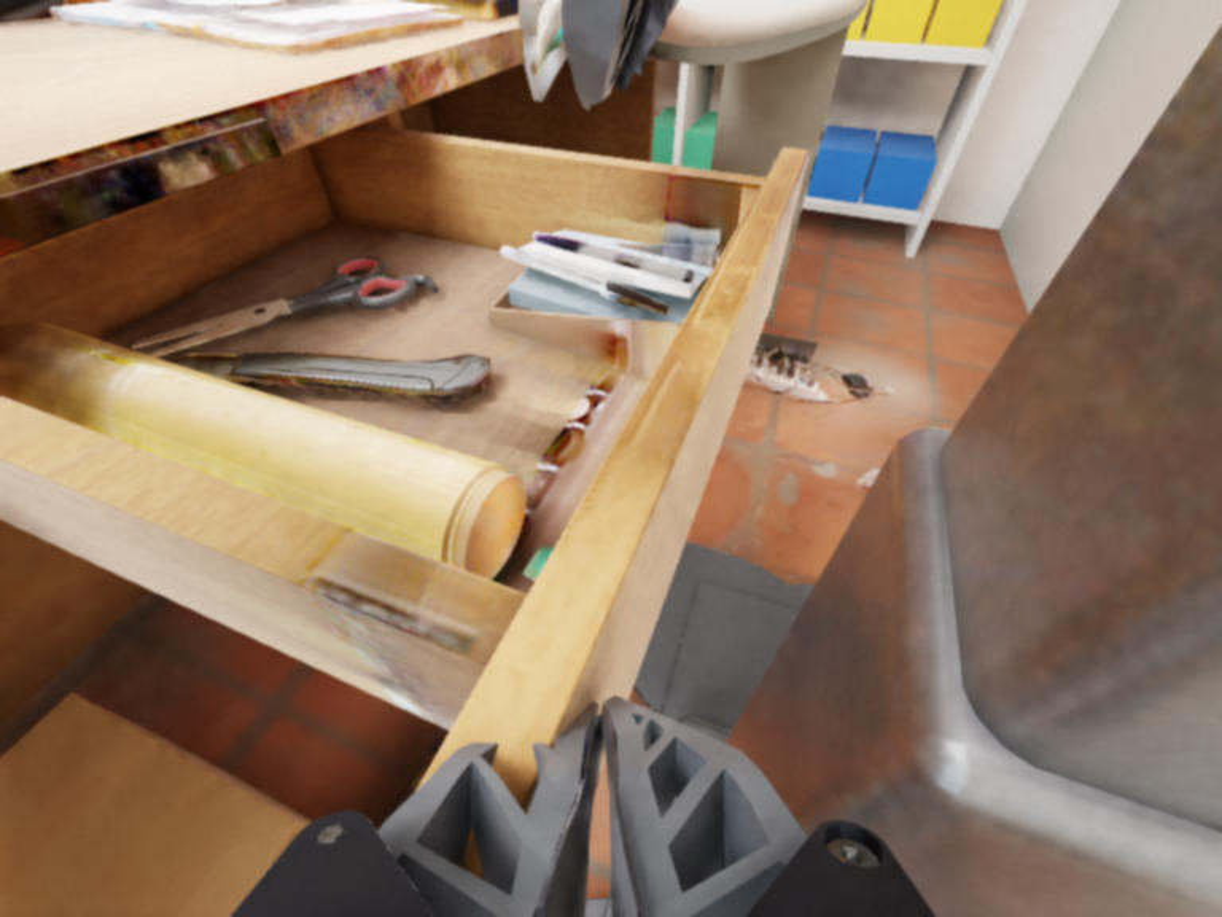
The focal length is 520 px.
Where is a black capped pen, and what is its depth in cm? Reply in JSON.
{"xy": [579, 280], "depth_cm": 31.3}
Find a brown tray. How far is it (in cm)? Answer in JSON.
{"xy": [635, 339], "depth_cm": 27.3}
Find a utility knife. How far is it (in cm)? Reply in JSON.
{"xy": [468, 374], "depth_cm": 26.2}
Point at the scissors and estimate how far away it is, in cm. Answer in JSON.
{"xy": [349, 293], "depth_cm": 33.2}
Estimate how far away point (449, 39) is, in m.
0.378
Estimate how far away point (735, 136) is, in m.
1.126
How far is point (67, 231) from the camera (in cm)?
19.4
